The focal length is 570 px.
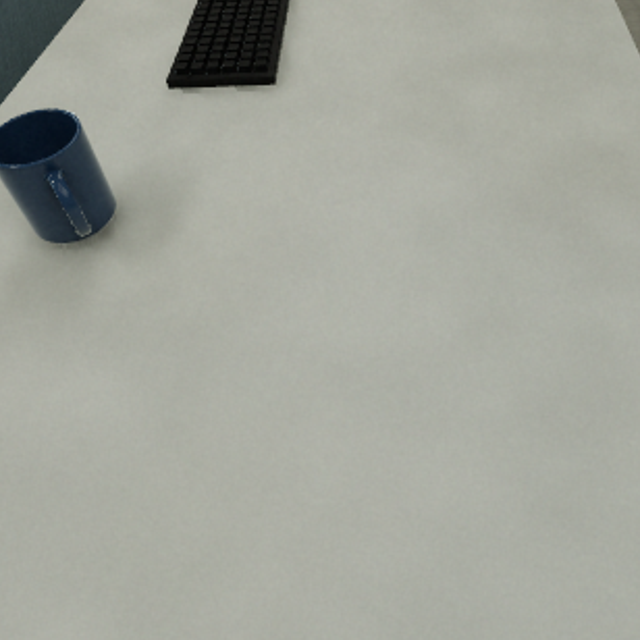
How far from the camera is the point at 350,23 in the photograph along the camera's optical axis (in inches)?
28.26

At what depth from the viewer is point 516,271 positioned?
46.9cm

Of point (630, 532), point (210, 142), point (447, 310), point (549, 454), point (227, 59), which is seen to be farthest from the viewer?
point (227, 59)

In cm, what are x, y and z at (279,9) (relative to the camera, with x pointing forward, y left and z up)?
(72.7, 5.5, 42.5)

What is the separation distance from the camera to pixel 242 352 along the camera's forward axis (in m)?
0.443

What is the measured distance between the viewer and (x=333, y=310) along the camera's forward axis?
0.459 metres

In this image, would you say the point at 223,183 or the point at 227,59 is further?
the point at 227,59

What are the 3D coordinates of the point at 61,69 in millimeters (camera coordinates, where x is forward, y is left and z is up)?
(701, 332, 329)

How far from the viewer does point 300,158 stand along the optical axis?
568 mm

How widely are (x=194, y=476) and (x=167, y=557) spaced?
0.164ft

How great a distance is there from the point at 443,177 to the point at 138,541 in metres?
0.396

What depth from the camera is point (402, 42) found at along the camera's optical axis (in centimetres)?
68.3

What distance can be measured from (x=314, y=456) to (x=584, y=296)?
0.803ft

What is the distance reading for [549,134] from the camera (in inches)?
22.21

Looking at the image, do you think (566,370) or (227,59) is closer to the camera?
(566,370)

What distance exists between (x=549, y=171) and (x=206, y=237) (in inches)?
12.93

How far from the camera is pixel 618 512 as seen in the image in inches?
14.22

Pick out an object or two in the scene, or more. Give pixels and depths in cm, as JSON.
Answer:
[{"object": "computer keyboard", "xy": [248, 44], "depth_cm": 66.7}, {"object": "desk mug", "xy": [50, 169], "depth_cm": 45.1}]
